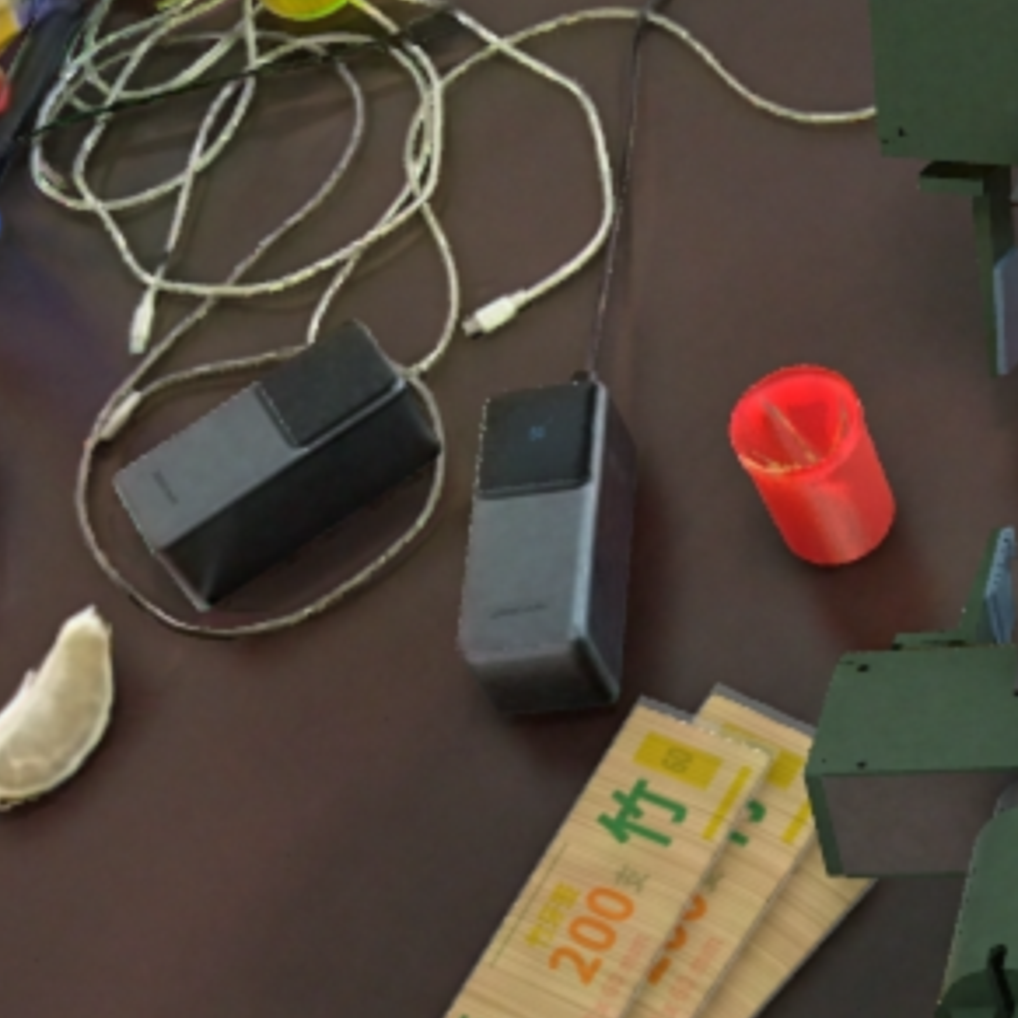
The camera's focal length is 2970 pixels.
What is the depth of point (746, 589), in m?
1.176
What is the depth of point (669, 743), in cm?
112.6
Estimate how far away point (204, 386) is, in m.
1.353
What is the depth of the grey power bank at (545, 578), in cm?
121.3
